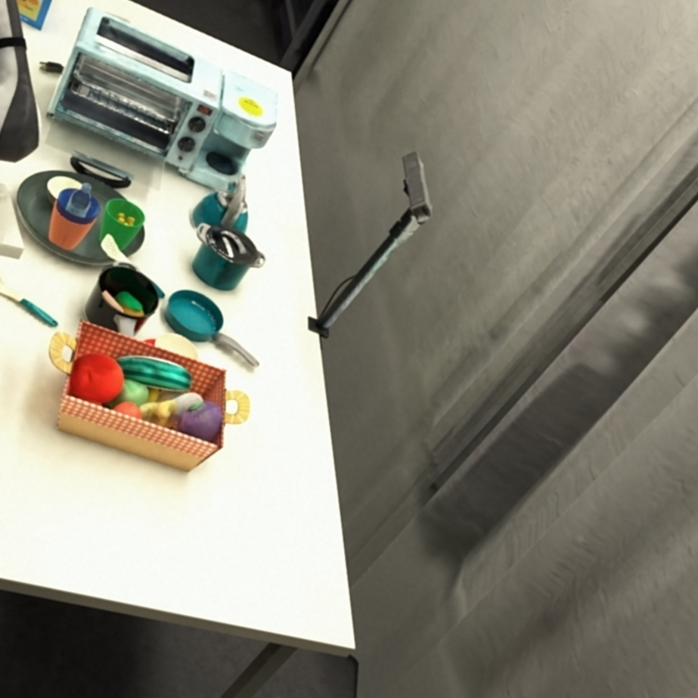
Q1. Distance of the teal frying pan located at <187, 313> from the lens? Give it in cm. Format: JSON
A1. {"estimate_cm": 190}

Q2. Is pixel <159, 85> farther from the camera than pixel <325, 664>? Format: JSON
A2. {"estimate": false}

Q3. distance camera pixel <42, 689>
Give it in cm. Format: JSON
A3. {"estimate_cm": 209}

Q4. Estimate how far from the lens pixel <247, 680> is. Give it in cm. Format: JSON
A4. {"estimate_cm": 170}

